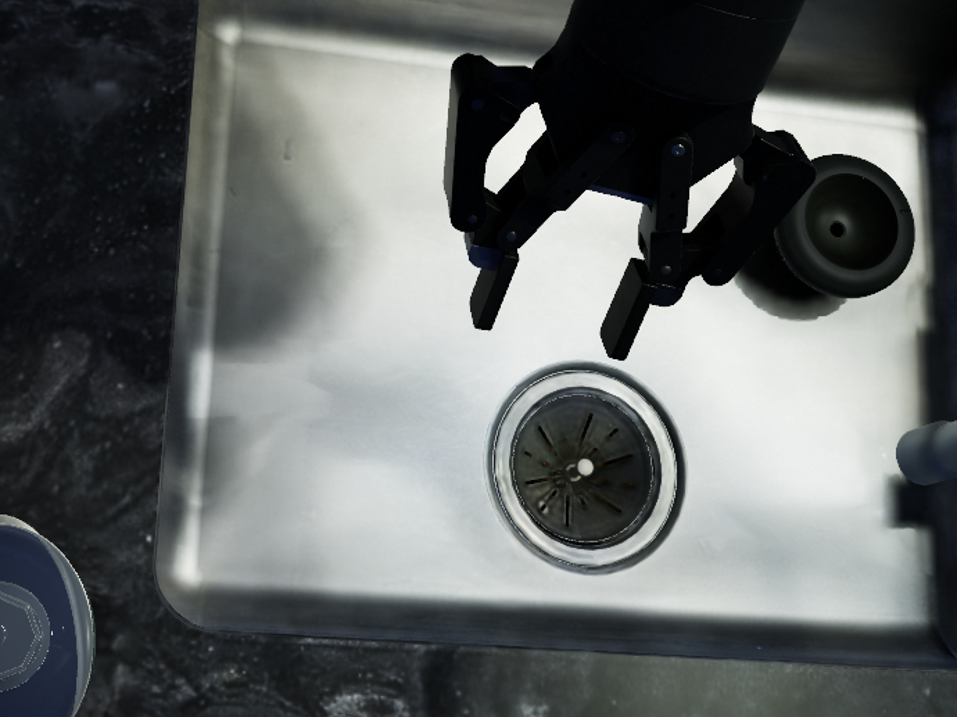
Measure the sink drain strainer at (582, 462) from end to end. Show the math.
Real size: about 8.8 cm
Edge pixels: (582, 394), (582, 541)
Size in pixels = 541 - 394 = 147 px
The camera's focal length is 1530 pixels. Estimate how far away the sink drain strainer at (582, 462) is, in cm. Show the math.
Depth = focal length * real size / size in pixels = 1530 * 8.8 / 147 = 91.6 cm
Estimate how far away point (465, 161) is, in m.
0.551
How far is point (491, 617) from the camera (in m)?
0.858
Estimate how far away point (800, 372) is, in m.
0.942
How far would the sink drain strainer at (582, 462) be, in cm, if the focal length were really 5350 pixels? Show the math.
Depth = focal length * real size / size in pixels = 5350 * 8.8 / 147 = 320.3 cm
